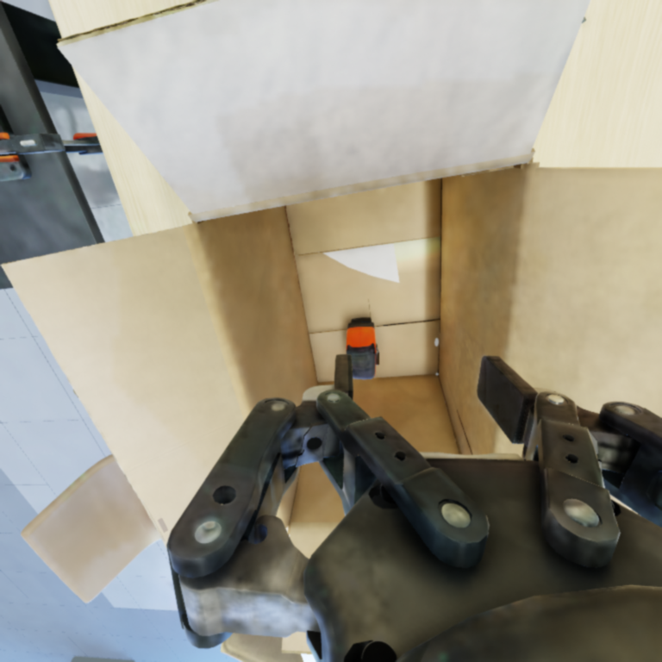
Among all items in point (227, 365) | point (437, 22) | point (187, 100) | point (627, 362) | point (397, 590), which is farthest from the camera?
point (227, 365)

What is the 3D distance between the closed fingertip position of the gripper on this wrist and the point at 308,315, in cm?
38.4

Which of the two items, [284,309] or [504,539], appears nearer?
[504,539]

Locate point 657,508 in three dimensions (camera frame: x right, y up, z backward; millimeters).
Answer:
(91, -50, -98)

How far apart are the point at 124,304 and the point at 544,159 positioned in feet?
1.56

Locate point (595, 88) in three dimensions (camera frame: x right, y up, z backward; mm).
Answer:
(290, 266, -383)

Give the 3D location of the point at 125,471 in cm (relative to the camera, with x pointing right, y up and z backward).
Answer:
(-15.6, -10.6, -26.4)

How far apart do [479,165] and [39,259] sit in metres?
0.25

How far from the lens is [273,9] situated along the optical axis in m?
0.12

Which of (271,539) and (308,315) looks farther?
(308,315)

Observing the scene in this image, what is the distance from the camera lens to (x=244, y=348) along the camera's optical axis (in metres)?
0.29

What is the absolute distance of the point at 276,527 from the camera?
80 mm

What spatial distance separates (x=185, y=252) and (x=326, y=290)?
0.31 metres

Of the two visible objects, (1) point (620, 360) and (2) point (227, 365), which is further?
(2) point (227, 365)

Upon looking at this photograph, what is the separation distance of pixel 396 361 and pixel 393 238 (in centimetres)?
20.0

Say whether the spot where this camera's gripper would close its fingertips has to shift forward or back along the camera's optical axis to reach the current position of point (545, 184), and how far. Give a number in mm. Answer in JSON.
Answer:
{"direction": "forward", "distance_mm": 20}

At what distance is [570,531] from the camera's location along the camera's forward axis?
6.5 centimetres

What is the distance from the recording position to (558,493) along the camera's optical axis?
73 mm

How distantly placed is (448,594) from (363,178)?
0.19 meters

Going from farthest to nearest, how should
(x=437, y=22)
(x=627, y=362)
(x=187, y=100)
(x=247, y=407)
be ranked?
(x=247, y=407), (x=627, y=362), (x=187, y=100), (x=437, y=22)

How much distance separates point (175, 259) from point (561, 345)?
0.25 m

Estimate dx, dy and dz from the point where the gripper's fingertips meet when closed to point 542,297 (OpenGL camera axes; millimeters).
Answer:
(89, 39, -42)

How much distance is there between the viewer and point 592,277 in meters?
0.18

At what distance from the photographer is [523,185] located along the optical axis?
0.667 feet

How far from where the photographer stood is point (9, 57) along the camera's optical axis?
397 millimetres

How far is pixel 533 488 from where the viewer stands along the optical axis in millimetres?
84

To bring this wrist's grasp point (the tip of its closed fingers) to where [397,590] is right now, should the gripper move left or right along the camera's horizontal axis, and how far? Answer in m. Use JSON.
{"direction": "left", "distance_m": 0.027}
